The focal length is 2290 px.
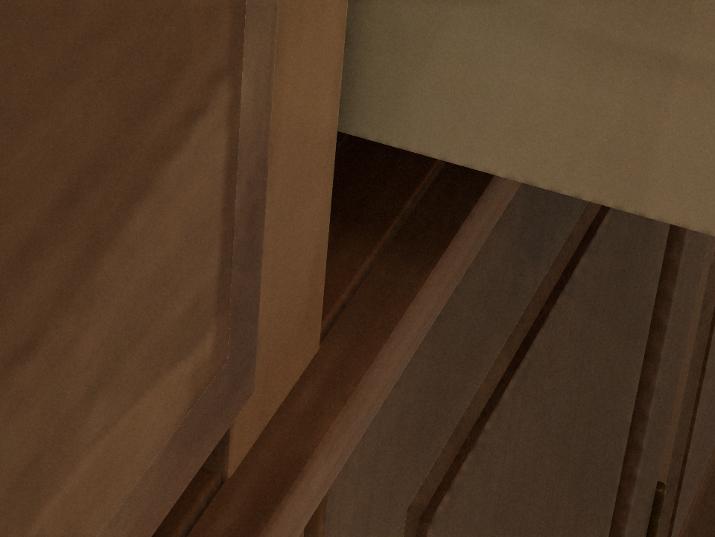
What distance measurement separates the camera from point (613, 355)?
66.4 centimetres

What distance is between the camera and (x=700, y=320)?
860mm

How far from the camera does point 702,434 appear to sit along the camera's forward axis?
3.107 feet

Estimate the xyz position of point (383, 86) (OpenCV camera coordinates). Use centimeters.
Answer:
(0.4, -2.9, 36.1)

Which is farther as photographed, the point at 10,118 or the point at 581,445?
the point at 581,445

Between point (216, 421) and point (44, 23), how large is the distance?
108 millimetres

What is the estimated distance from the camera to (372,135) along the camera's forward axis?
1.204 feet

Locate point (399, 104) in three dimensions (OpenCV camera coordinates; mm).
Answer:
(7, -26, 362)

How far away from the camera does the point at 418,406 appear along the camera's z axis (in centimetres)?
43.3

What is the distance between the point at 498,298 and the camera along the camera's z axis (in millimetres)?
476

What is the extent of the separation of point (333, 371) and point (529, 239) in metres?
0.14

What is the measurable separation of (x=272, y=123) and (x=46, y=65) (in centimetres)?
9.2

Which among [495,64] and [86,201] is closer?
[86,201]

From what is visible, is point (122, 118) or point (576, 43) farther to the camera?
point (576, 43)

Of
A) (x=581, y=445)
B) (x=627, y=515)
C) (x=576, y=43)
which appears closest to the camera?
(x=576, y=43)

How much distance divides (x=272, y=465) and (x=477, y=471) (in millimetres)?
184

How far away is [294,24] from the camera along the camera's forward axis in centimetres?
30.6

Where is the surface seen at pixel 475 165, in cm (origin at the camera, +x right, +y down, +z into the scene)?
(1.9, -1.6, 36.3)

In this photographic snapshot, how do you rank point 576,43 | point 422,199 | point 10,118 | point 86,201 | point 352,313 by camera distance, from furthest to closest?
1. point 422,199
2. point 352,313
3. point 576,43
4. point 86,201
5. point 10,118

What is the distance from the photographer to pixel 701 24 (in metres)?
0.34

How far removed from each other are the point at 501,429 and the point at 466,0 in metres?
0.20

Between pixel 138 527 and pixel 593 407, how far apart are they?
0.37m

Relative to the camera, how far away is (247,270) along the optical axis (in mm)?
307
